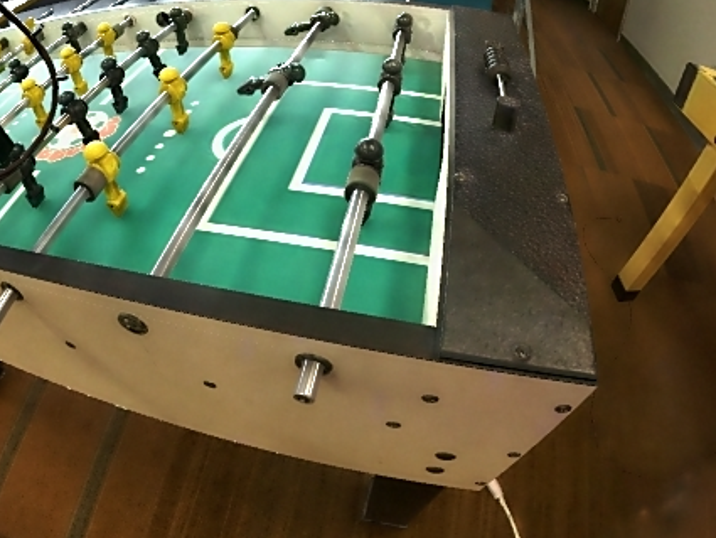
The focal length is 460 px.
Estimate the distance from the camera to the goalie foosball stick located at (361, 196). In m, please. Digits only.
0.417

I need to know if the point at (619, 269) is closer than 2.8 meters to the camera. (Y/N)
Y

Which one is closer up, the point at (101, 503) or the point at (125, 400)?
point at (125, 400)

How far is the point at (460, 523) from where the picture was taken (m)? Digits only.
0.954

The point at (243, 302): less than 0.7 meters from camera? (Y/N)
Y

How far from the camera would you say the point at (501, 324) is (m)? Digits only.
0.296

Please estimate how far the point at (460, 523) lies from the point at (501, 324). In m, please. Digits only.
0.882

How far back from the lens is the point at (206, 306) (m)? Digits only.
0.300

